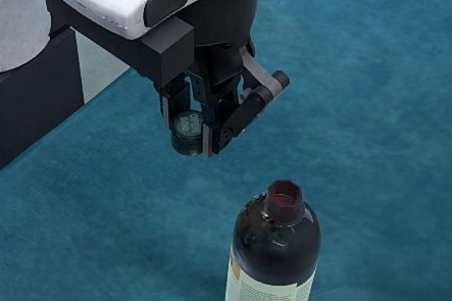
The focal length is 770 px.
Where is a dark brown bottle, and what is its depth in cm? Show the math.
Location: (278, 263)
Edges: (230, 248), (318, 258)
Span in pixels = √((318 - 230)² + (258 - 248)²) = 89 px
Physical span ≈ 6.5 cm
Distance = focal length × physical span / span in pixels = 770 × 6.5 / 89 = 56.2 cm
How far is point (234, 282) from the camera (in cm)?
60.0
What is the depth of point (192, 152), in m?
0.55
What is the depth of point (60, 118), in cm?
101.1
